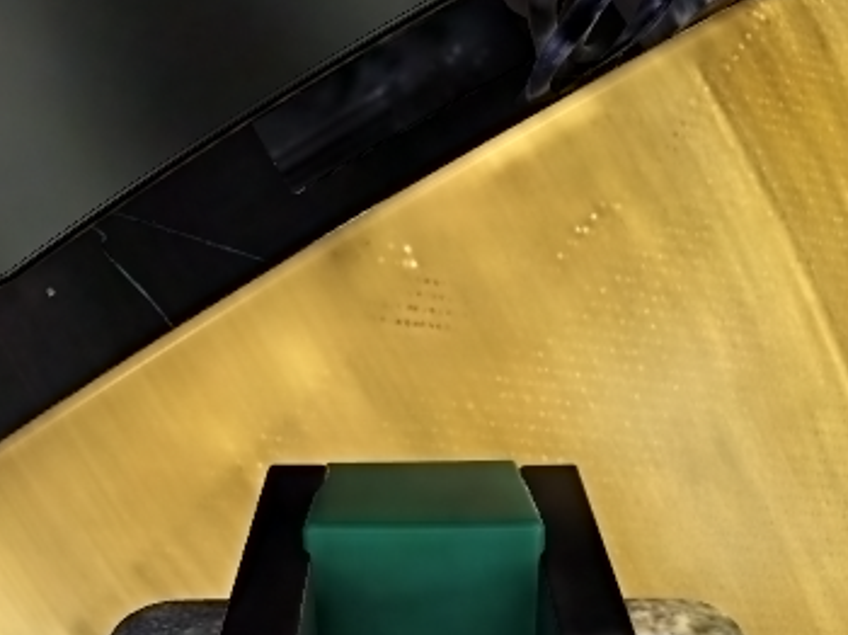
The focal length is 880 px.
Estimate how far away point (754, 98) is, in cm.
14.9
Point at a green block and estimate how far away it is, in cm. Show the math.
Position in the image: (439, 546)
Edge pixels: (315, 595), (537, 595)
Span in the image = 537 - 315 = 222 px
Physical span ≈ 2.4 cm
Depth = focal length * physical span / span in the image = 880 * 2.4 / 222 = 9.5 cm
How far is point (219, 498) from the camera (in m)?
0.159
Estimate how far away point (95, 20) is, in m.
0.144
